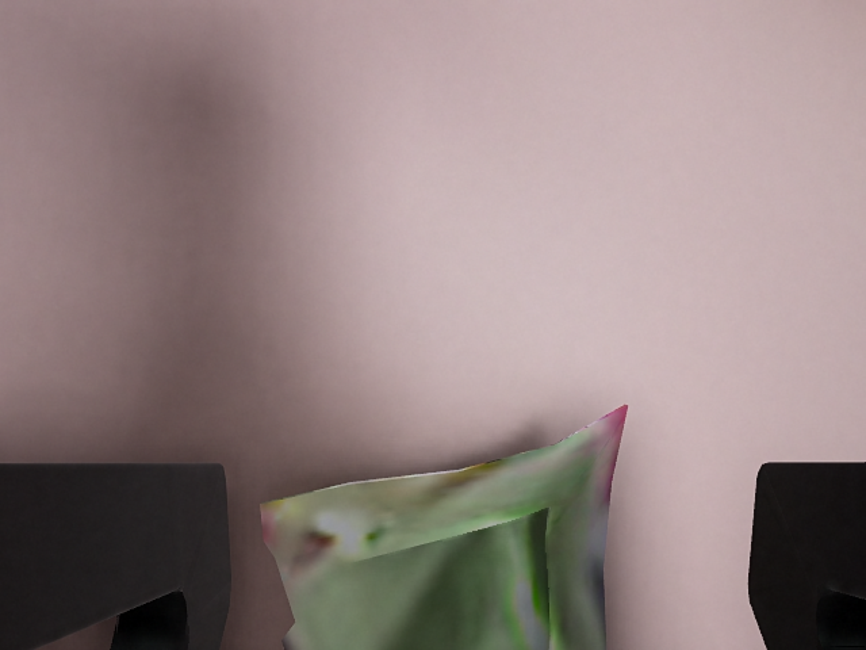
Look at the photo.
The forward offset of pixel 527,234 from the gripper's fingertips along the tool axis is 2.4 in.
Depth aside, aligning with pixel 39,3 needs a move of 2.3 in to the left and 2.2 in up.
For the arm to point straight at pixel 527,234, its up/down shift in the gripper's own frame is 0.9 in up.
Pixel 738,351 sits 3.2 in from the gripper's fingertips.
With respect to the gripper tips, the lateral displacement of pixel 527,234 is 0.4 in to the right.
